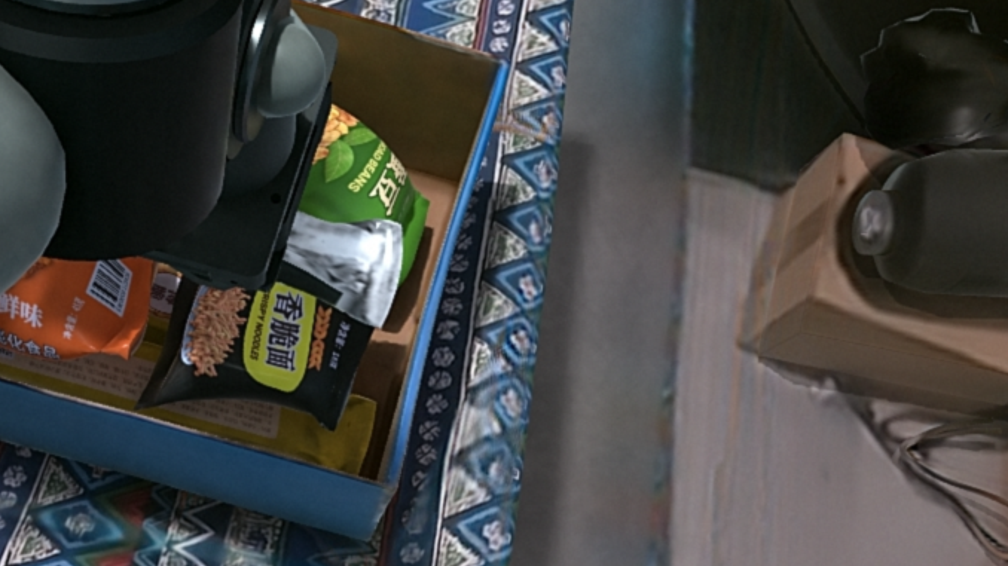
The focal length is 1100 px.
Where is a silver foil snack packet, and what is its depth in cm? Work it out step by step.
Location: (338, 266)
Endpoints: (329, 304), (355, 221)
Size in the image = sqrt((355 - 329)^2 + (304 - 221)^2) = 87 px
True size: about 3.9 cm
Distance = focal length * true size / size in the image = 1100 * 3.9 / 87 = 49.3 cm
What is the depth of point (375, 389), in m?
0.609
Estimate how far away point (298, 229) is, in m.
0.475
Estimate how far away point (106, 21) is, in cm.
20.0
